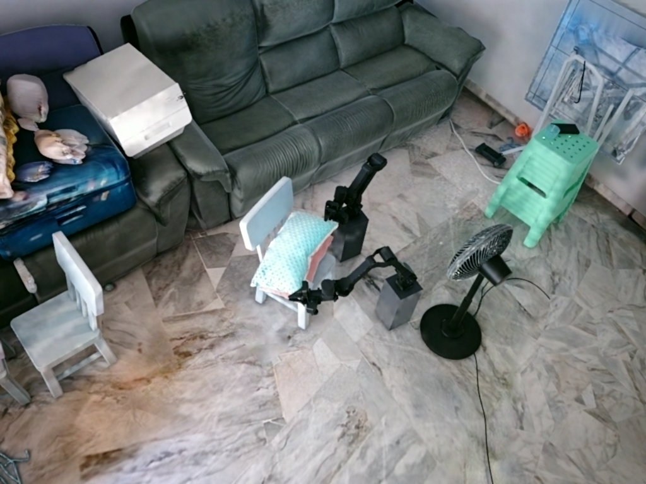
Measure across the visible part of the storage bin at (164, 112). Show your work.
True size ≈ 52.4 cm
Opposite edges: (97, 57), (169, 139)
Size in the image = √((169 − 97)² + (139 − 57)²) = 109 px
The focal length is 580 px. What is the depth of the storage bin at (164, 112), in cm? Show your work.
Depth = focal length × true size ÷ size in the image = 580 × 52.4 ÷ 109 = 278.8 cm
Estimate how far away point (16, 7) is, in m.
2.792
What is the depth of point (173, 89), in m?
2.750
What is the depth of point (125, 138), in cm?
267.4
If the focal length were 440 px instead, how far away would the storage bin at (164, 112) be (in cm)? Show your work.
Depth = focal length × true size ÷ size in the image = 440 × 52.4 ÷ 109 = 211.5 cm
